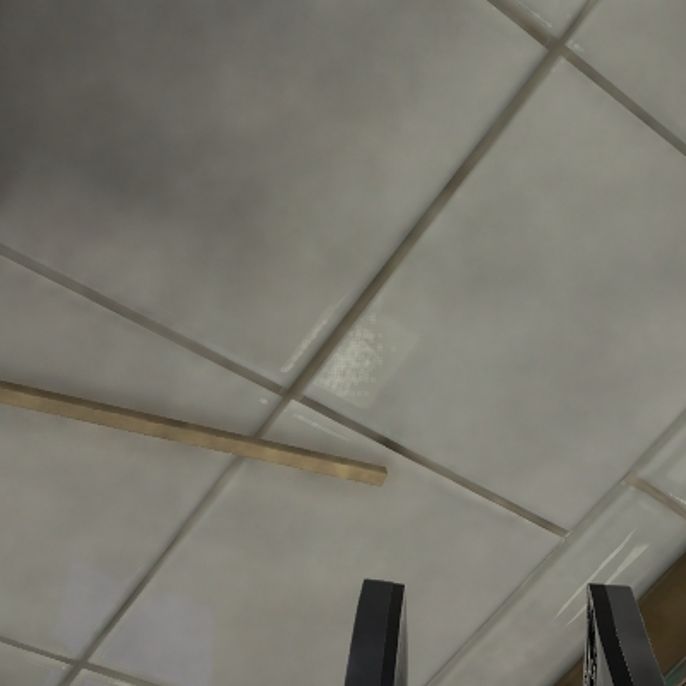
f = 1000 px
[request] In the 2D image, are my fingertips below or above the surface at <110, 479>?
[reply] below
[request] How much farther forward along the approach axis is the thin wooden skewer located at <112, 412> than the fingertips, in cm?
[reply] 10.0 cm
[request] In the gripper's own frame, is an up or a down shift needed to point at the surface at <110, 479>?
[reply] down
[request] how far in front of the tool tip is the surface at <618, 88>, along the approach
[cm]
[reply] 11.1 cm
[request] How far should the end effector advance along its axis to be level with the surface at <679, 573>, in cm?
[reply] 34.2 cm
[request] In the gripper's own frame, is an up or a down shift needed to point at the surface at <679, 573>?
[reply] down
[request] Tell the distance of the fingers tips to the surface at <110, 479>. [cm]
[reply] 14.8 cm
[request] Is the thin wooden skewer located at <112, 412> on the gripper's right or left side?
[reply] left
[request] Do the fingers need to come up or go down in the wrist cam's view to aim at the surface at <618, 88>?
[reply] up
